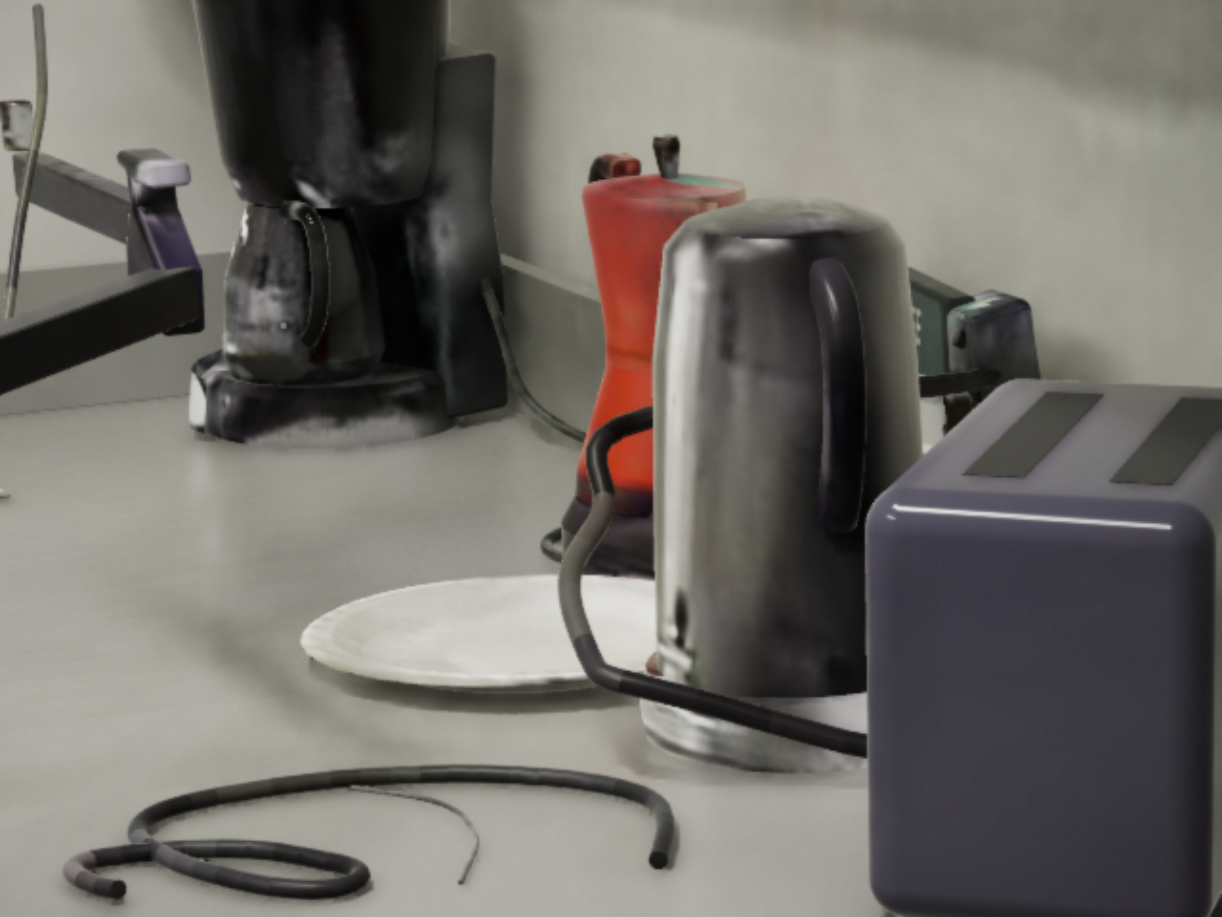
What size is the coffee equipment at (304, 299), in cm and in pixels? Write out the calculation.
True size ≈ 12.8 cm
Edges: (304, 202), (304, 385)
Size in the image = 385 - 202 = 183 px
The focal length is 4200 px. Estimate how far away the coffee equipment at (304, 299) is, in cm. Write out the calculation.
Distance from the camera = focal length × true size / size in the image = 4200 × 12.8 / 183 = 293.8 cm
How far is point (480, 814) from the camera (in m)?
2.02
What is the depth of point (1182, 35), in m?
2.10
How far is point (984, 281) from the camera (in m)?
2.32
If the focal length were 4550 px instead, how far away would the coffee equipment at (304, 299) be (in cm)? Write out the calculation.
Distance from the camera = focal length × true size / size in the image = 4550 × 12.8 / 183 = 318.3 cm
